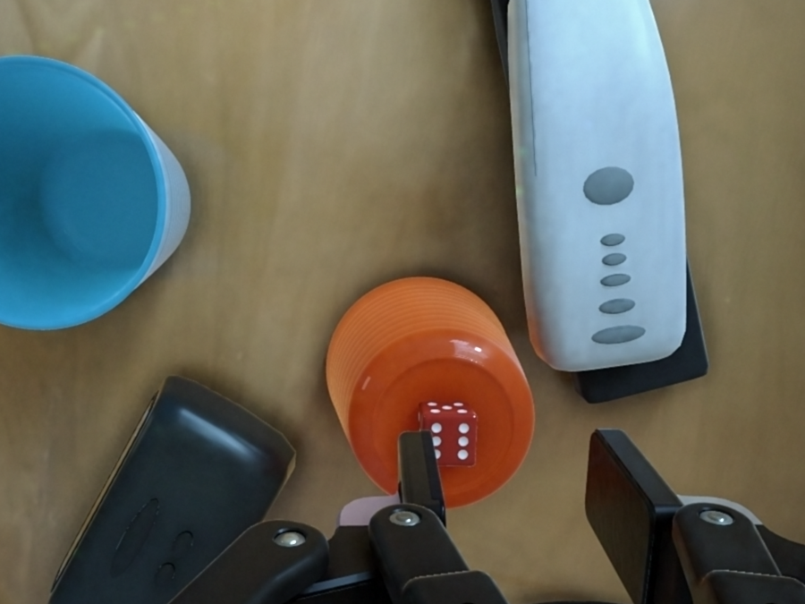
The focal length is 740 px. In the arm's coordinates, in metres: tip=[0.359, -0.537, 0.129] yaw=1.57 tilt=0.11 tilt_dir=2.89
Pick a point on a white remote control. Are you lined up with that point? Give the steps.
White remote control: at (614, 168)
Spot straight below the gripper: (476, 420)
Offset right in the image ≈ 0.048 m
Offset up in the image ≈ 0.070 m
Image right, in the arm's axes = (cos(yaw), sin(yaw)) = (cos(1.57), sin(1.57)) = (0.001, 1.000)
Image up, in the arm's axes = (-sin(yaw), cos(yaw)) = (-1.000, 0.001)
Move = offset right × image right + offset up × image up = 0.048 × (0.001, 1.000) + 0.070 × (-1.000, 0.001) = (-0.070, 0.048) m
New position = tip + move = (0.359, -0.537) + (-0.070, 0.048) = (0.289, -0.489) m
Length of the move = √((-0.070)² + 0.048²) = 0.085 m
Lined up (within 0.02 m)? 0.085 ≥ 0.02, so no
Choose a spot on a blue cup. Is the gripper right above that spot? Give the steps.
Blue cup: at (81, 181)
Spot straight below the gripper: (476, 420)
Offset right in the image ≈ -0.140 m
Offset up in the image ≈ 0.070 m
Image right, in the arm's axes = (cos(yaw), sin(yaw)) = (cos(1.57), sin(1.57)) = (0.001, 1.000)
Image up, in the arm's axes = (-sin(yaw), cos(yaw)) = (-1.000, 0.001)
Move = offset right × image right + offset up × image up = -0.140 × (0.001, 1.000) + 0.070 × (-1.000, 0.001) = (-0.070, -0.140) m
New position = tip + move = (0.359, -0.537) + (-0.070, -0.140) = (0.289, -0.677) m
Length of the move = √((-0.070)² + (-0.140)²) = 0.157 m
Lined up (within 0.02 m)? 0.157 ≥ 0.02, so no
